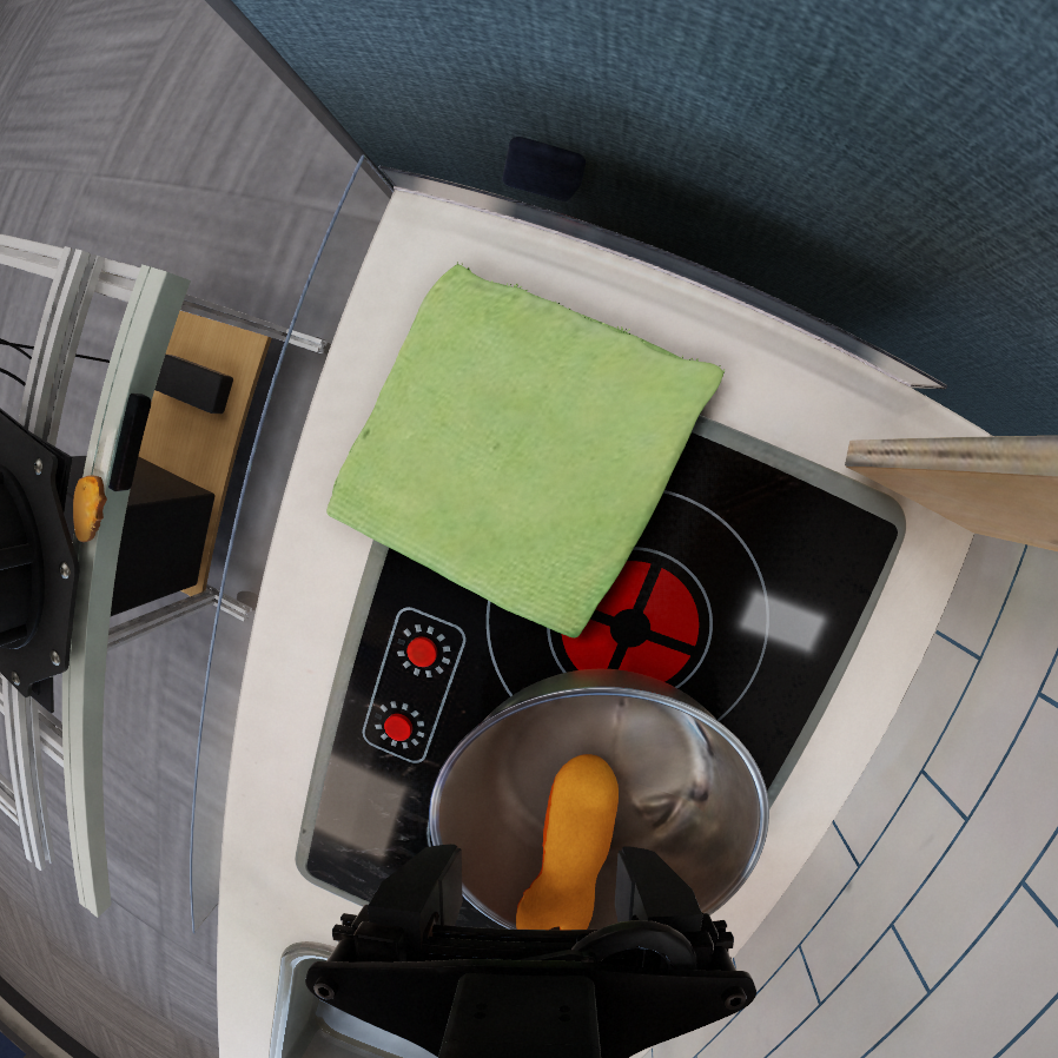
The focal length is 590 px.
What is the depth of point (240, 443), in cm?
89.0
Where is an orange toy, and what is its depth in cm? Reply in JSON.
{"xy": [581, 802], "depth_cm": 19.9}
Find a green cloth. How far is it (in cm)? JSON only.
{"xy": [553, 485], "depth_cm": 20.4}
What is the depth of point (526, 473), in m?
0.204
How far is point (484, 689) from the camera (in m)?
0.225
